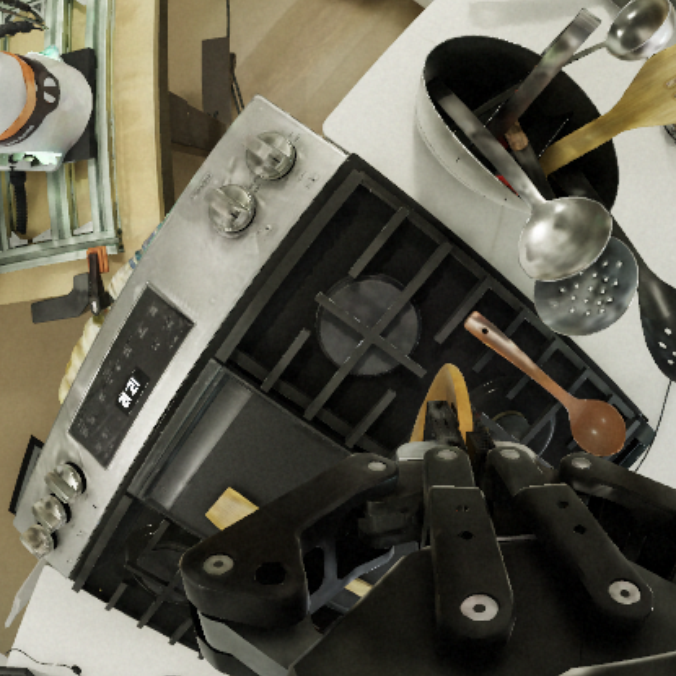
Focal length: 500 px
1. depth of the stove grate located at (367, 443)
60.3 cm.
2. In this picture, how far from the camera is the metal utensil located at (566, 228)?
34.8 cm.
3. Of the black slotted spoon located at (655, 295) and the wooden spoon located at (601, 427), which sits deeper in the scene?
The wooden spoon.
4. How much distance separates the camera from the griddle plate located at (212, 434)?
58.4 cm.
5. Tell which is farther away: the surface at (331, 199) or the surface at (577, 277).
The surface at (331, 199).
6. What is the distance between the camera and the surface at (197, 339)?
56.5 cm.
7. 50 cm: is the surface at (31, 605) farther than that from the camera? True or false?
True.
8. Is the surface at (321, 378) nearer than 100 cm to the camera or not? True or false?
True.
